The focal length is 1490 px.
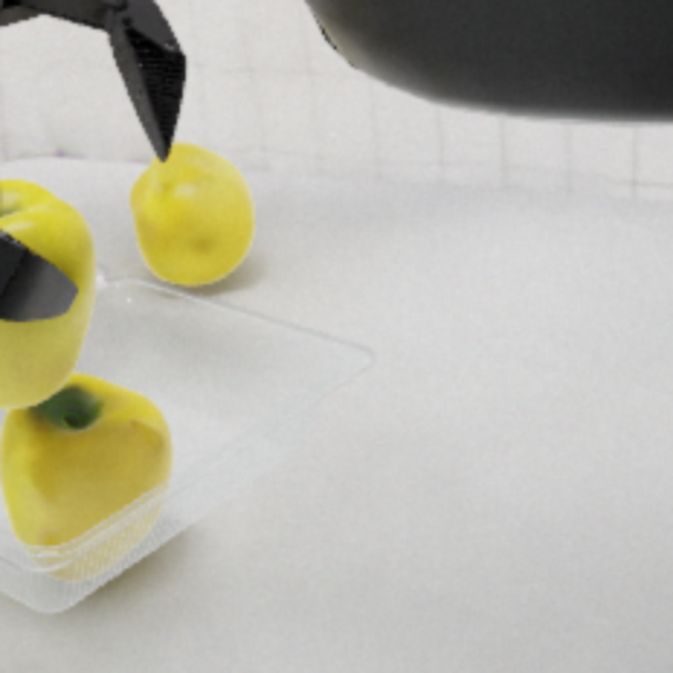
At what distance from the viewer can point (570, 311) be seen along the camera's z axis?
0.861 m

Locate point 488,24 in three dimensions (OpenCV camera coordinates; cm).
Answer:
(3.2, -6.5, 31.4)

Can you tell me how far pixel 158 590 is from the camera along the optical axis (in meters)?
0.645

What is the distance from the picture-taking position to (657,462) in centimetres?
71.6

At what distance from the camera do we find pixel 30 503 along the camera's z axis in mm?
621

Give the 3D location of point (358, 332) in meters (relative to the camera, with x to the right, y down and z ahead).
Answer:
(0.012, -0.003, 0.854)

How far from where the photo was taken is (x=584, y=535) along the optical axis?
0.667m

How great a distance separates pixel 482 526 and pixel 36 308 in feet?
0.806

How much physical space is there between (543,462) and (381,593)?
12.6 centimetres

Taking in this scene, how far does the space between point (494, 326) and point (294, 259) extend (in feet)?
0.518

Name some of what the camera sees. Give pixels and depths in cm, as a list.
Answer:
- round yellow produce (187, 216): 88.0 cm

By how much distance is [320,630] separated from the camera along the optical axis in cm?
61.6

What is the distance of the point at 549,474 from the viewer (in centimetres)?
71.2

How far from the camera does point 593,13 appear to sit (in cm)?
30.4
